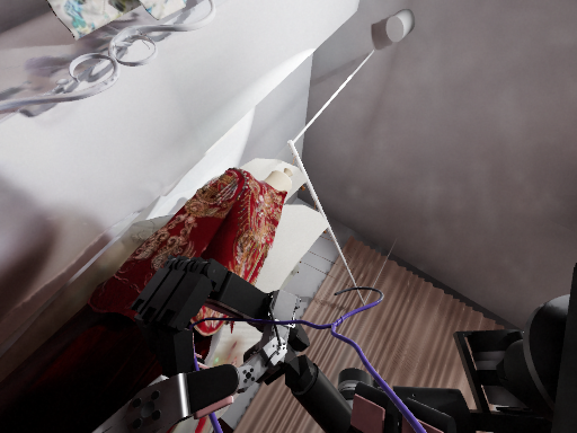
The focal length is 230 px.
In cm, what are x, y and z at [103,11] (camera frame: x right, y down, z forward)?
(-34.7, -38.2, 43.8)

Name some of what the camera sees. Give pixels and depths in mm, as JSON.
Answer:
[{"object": "purple tube", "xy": [396, 399], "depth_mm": 145}]

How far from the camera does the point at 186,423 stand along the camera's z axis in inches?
24.99

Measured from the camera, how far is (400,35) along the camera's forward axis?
1.325m

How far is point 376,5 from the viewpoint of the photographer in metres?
1.338

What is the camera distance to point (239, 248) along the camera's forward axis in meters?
0.619

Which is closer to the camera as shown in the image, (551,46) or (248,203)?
(248,203)

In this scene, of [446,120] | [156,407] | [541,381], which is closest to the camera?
[156,407]

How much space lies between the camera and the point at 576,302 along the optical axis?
1.056 feet

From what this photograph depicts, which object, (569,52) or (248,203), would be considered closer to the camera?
(248,203)

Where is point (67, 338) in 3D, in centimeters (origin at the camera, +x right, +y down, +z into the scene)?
(-46.6, 25.8, 49.3)

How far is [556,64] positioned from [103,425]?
189.6 centimetres

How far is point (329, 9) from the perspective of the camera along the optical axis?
1.147 meters

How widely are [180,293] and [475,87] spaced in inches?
72.53

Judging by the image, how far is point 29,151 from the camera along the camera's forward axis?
1.558ft

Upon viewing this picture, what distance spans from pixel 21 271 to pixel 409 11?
1.941m

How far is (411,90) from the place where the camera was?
1.576m

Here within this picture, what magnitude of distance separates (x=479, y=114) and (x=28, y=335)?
7.646ft
